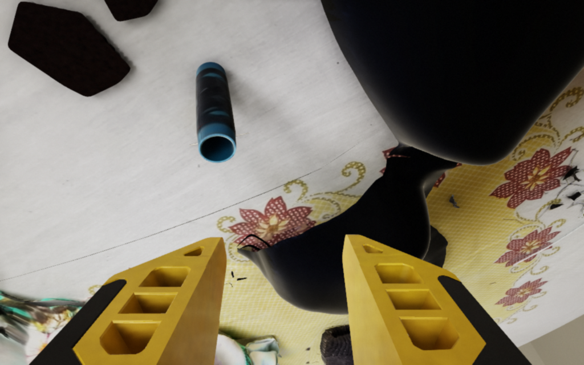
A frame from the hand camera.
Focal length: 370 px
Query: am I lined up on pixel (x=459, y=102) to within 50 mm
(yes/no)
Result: no
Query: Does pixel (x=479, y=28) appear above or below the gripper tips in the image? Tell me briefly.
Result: Pixel (x=479, y=28) appears above the gripper tips in the image.
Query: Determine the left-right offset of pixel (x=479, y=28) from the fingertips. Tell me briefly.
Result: It comes to 63 mm to the right.
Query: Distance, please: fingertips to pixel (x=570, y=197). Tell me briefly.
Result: About 328 mm.
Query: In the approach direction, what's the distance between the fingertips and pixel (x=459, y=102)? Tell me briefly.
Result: Something like 40 mm.
